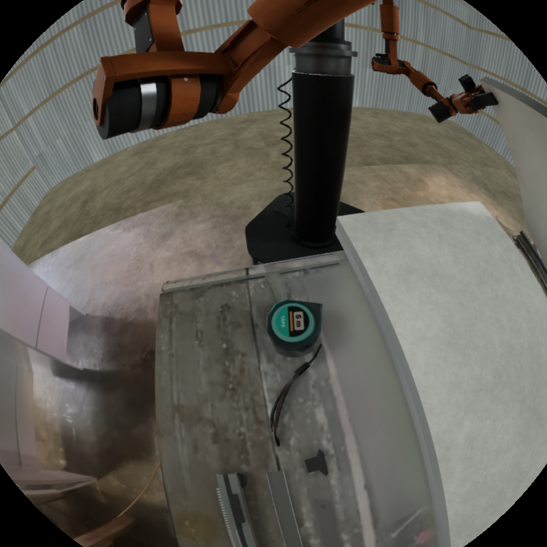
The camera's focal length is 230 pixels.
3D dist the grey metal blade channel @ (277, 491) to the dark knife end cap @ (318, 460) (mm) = 61
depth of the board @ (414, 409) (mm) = 202
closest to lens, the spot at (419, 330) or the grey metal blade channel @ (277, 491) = grey metal blade channel @ (277, 491)
